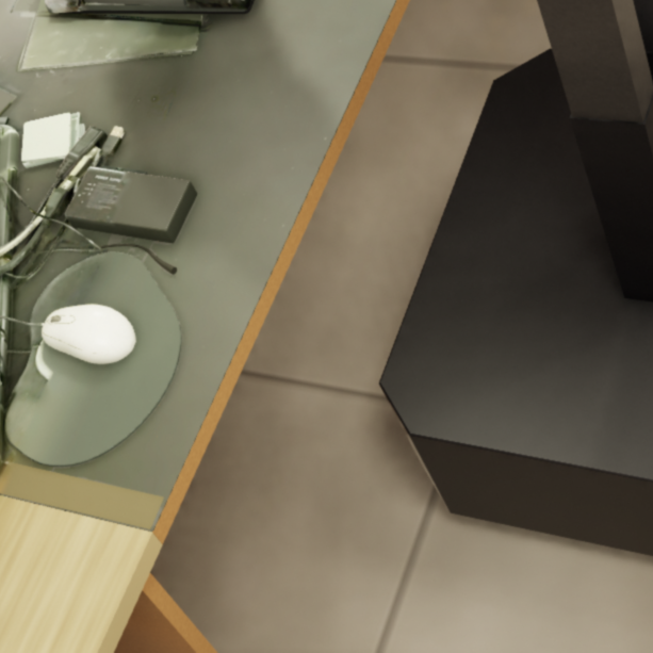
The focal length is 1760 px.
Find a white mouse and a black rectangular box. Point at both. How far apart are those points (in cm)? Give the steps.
White mouse: pixel (105, 330), depth ≈ 168.5 cm
Black rectangular box: pixel (112, 210), depth ≈ 178.4 cm
Difference in the image plane ≈ 11.7 cm
Depth difference = 178.4 − 168.5 = 9.9 cm
Distance = √(difference in the image plane² + depth difference²) = √(11.7² + 9.9²) = 15.3 cm
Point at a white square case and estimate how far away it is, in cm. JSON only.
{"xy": [43, 139], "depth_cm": 189.6}
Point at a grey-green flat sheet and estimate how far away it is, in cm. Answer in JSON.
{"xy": [132, 41], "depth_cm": 194.7}
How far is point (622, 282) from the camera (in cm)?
208.6
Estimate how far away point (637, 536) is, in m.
2.105
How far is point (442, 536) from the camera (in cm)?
230.3
